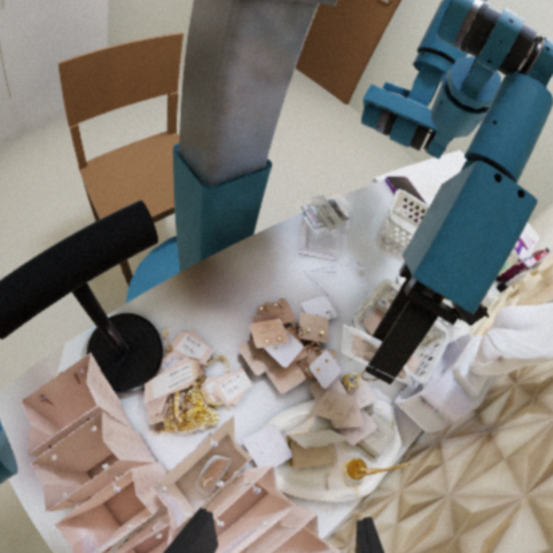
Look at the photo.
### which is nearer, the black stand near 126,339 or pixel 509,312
Pixel 509,312

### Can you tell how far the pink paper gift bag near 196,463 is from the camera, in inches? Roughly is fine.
14 in

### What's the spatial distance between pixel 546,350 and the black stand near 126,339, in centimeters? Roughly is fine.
53 cm

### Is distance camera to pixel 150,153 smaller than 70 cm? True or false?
False

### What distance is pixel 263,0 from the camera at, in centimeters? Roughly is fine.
27 cm

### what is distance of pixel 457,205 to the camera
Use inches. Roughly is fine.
6 in

